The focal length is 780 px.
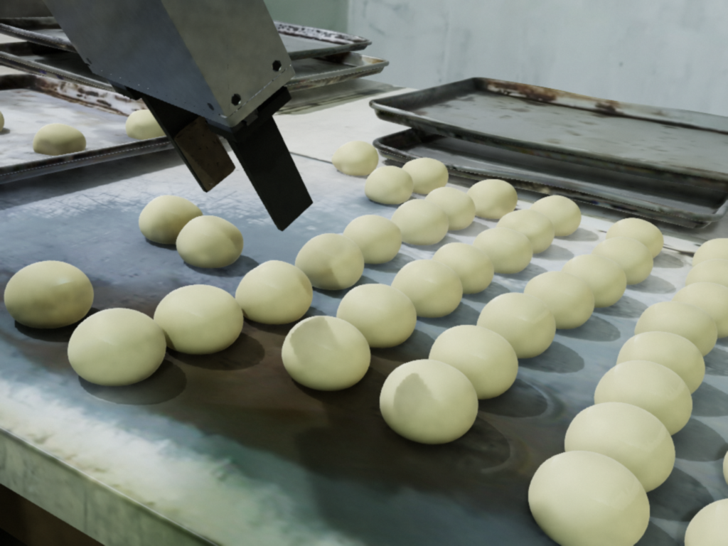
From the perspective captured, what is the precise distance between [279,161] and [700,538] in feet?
0.93

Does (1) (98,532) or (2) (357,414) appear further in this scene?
(2) (357,414)

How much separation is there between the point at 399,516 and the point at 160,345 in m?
0.19

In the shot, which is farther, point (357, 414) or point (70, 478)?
point (357, 414)

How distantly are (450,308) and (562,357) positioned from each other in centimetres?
9.4

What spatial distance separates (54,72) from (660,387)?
4.004ft

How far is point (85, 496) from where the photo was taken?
405 mm

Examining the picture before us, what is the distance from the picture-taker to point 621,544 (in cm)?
37.0

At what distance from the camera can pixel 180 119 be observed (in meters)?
0.47

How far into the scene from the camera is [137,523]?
38.8 centimetres

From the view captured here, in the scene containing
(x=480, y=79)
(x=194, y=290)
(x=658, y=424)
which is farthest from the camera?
(x=480, y=79)

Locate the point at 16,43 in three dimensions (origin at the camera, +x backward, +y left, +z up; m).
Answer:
(-1.513, 0.674, 0.446)

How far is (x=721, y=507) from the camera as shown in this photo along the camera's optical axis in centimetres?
37.3

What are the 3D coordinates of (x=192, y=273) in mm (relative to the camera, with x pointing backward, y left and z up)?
(-660, 145, 0)

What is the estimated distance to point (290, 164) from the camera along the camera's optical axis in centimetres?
43.3

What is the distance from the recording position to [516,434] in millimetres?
476

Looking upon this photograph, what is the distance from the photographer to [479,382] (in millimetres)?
496

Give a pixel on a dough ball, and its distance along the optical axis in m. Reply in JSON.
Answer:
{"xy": [608, 501], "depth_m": 0.368}
